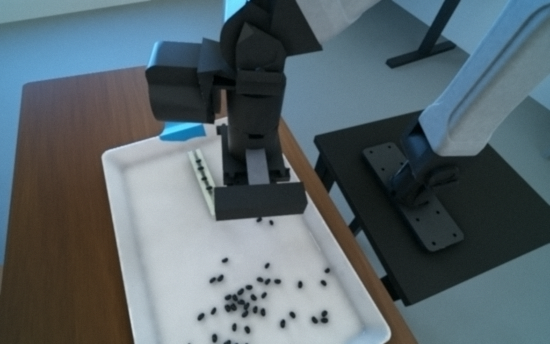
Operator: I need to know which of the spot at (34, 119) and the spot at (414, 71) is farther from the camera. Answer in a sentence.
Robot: The spot at (414, 71) lies farther out.
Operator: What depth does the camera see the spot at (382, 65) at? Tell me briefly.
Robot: About 1913 millimetres from the camera.
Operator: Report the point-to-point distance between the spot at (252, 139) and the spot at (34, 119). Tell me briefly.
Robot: Straight line: 470 millimetres.
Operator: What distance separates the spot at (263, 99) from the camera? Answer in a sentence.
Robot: I'd estimate 238 millimetres.
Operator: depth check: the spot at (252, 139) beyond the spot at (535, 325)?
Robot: no
